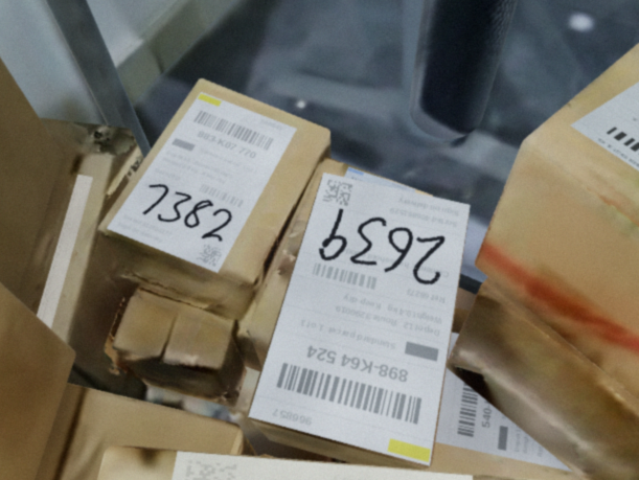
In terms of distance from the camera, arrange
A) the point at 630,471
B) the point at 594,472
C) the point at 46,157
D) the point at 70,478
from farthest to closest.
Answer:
the point at 46,157, the point at 594,472, the point at 630,471, the point at 70,478

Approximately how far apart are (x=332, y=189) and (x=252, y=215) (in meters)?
0.099

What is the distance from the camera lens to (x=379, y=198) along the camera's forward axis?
11.90 inches

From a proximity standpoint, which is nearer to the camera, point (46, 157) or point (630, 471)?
point (630, 471)

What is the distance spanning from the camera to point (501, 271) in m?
0.308

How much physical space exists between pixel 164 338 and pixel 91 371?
6.2 cm

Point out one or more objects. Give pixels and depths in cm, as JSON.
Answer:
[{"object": "parcel", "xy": [501, 369], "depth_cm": 35.0}]

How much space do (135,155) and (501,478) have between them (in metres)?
0.439

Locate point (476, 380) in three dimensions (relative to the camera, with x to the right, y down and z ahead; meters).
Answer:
(0.098, 0.087, 0.378)

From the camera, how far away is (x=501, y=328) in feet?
1.071

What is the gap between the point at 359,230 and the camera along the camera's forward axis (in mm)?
296

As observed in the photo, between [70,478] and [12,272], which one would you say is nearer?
[70,478]

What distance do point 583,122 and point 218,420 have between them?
20.0 centimetres

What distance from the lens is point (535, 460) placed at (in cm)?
36.6

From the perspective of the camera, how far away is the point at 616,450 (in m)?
0.317

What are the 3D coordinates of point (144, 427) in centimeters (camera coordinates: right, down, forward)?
(-7.5, 8.1, 26.7)

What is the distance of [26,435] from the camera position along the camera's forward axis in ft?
0.810

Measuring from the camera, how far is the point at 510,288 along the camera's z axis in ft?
1.015
